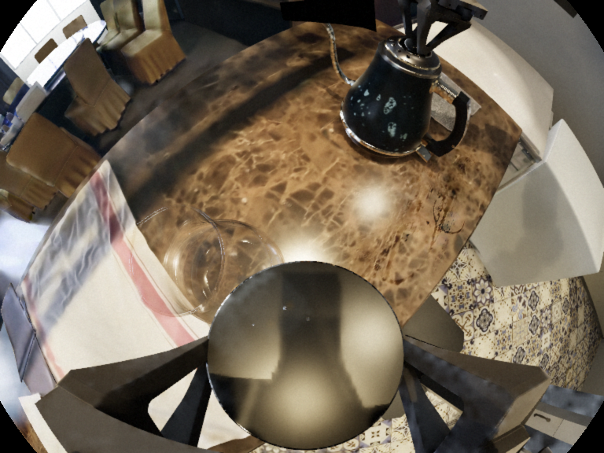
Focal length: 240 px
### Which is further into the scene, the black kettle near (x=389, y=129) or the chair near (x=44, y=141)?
I think the chair.

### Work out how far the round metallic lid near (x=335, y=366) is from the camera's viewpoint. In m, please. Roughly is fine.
Depth: 0.09 m.

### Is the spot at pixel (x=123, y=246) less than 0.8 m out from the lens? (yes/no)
Yes.

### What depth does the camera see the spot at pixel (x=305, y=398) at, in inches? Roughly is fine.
Roughly 3 in.

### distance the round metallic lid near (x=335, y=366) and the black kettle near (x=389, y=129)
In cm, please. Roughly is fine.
Around 32 cm, point to point.

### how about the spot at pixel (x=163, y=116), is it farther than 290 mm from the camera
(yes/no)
Yes.

